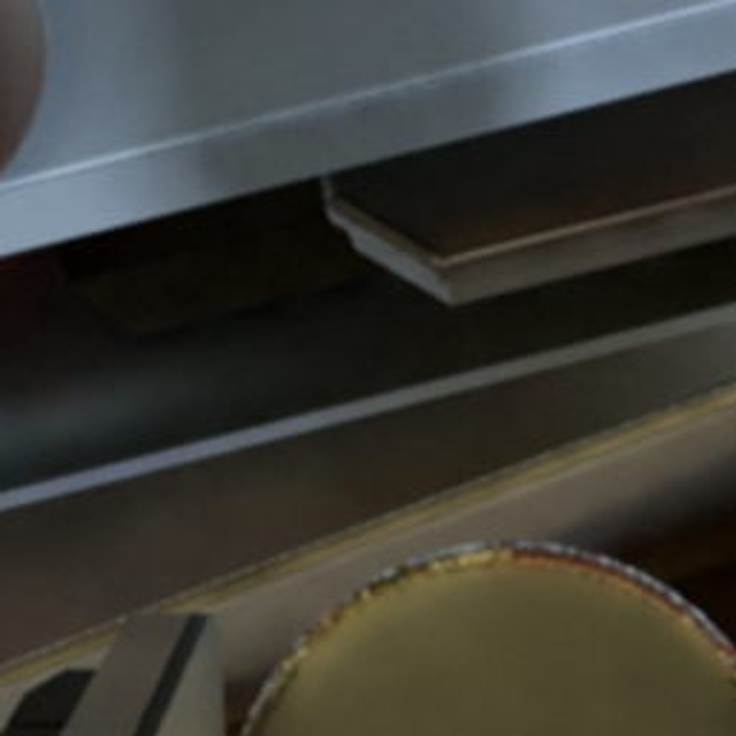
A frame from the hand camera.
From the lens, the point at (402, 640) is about 0.162 m away.
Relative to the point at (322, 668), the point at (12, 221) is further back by 0.120 m.
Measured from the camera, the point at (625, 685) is 0.160 m away.
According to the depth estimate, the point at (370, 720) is 0.161 m from the camera.
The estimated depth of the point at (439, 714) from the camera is 0.161 m.
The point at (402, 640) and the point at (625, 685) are 0.020 m apart.
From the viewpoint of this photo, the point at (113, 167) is 0.267 m away.
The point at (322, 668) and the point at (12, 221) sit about 0.138 m from each other.
